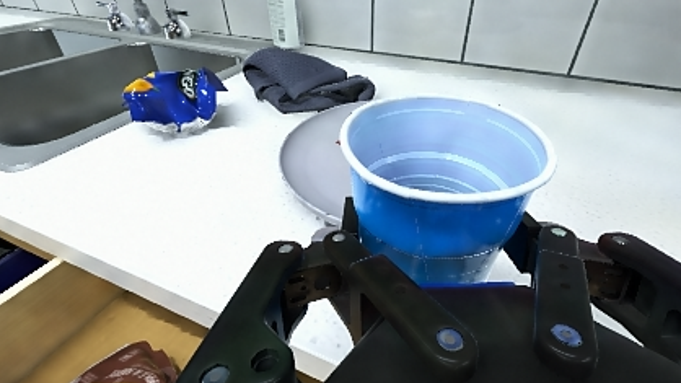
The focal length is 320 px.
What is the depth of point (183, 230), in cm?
28.3
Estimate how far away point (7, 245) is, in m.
0.879
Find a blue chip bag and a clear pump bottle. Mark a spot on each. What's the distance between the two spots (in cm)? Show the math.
Blue chip bag: pixel (186, 103), depth: about 41.1 cm
Clear pump bottle: pixel (284, 12), depth: about 68.7 cm
Difference across the image: about 26.0 cm
Depth difference = 68.7 - 41.1 = 27.6 cm
Total distance = sqrt(difference across the image^2 + depth difference^2) = sqrt(26.0^2 + 27.6^2) = 37.9 cm
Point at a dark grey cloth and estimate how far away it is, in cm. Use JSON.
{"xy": [268, 61], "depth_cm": 48.8}
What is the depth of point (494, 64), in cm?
65.2
